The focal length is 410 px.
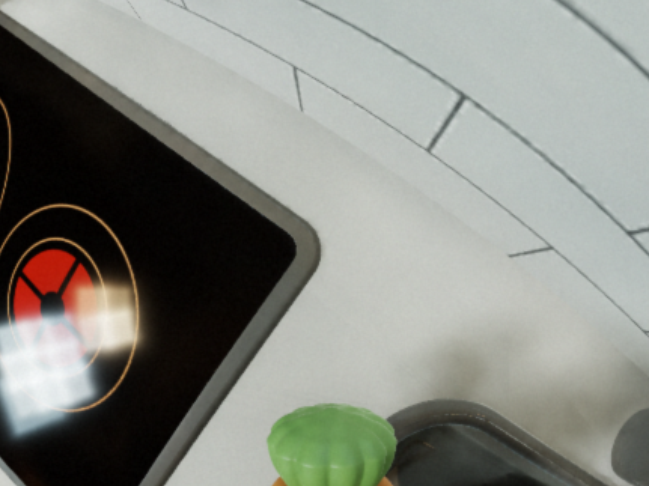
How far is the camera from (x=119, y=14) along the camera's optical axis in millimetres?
167

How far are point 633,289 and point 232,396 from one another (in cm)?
14.2

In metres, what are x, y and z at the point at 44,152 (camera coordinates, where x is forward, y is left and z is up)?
(0.156, 0.131, 0.043)

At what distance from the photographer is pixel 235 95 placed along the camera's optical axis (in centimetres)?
15.8

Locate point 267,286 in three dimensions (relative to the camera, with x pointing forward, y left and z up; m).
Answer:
(0.146, 0.021, -0.016)

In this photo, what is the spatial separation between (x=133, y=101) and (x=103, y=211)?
50 mm

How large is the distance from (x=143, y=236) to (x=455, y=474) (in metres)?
0.20

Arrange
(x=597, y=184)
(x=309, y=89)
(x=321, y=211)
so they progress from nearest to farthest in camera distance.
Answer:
1. (x=597, y=184)
2. (x=309, y=89)
3. (x=321, y=211)

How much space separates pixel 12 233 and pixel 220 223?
108mm

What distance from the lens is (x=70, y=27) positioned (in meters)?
0.17

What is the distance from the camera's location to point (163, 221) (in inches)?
5.89

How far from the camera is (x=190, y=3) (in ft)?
0.39

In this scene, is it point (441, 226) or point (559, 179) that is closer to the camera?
point (559, 179)

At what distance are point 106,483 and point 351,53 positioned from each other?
7.41 inches

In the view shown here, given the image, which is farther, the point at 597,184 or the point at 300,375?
the point at 300,375

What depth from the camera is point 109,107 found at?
0.16 meters

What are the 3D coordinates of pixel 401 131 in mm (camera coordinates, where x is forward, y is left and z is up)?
(116, -23, 33)

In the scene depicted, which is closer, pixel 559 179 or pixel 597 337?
pixel 559 179

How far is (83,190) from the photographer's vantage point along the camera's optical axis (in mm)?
153

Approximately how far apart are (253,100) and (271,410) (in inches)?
4.82

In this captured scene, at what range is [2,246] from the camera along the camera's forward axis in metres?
0.15

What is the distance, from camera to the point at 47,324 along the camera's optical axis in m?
0.15

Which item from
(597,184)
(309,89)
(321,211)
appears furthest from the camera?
(321,211)
